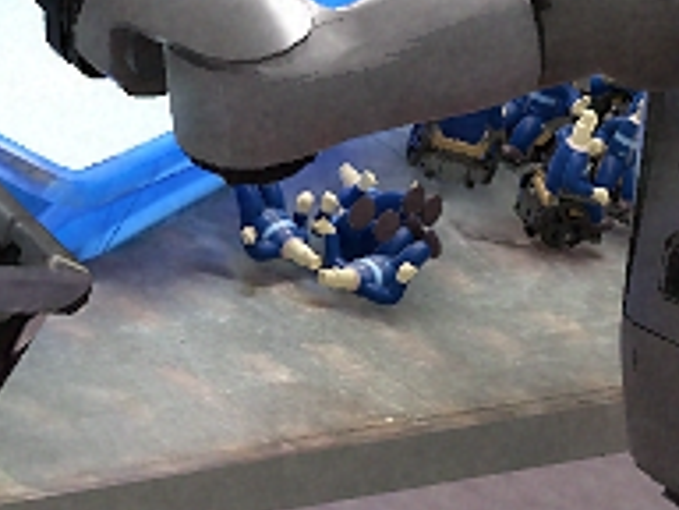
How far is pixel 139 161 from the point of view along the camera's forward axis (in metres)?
3.628

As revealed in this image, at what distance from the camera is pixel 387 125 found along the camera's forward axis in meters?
3.349

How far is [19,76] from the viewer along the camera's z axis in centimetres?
380.4

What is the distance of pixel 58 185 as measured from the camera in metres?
3.590

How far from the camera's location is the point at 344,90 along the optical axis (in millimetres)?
3326

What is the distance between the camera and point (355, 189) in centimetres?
376.8

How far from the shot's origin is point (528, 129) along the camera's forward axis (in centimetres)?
388.9

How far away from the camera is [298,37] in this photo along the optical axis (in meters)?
3.328

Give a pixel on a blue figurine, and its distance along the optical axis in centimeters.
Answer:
(366, 231), 373.2 centimeters
